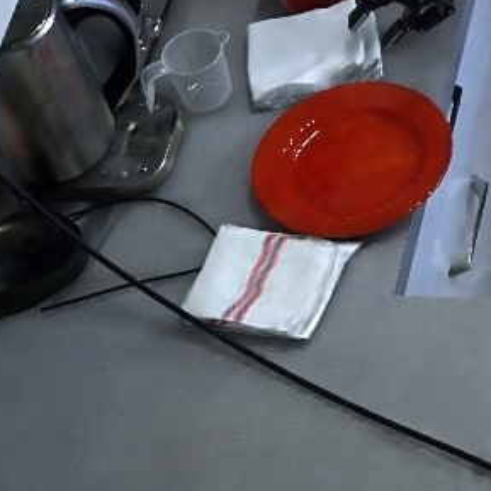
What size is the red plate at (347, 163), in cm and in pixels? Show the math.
Physical size ≈ 25.6 cm
Edges: (255, 192), (449, 127)
Size in the image = √((449 - 255)² + (192 - 127)²) = 205 px
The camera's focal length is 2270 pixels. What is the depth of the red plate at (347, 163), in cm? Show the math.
Depth = focal length × physical size / size in the image = 2270 × 25.6 / 205 = 283.5 cm
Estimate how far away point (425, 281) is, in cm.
295.9
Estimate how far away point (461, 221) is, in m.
3.122
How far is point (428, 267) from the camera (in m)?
2.973
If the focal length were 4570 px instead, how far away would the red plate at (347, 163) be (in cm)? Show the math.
Depth = focal length × physical size / size in the image = 4570 × 25.6 / 205 = 570.7 cm
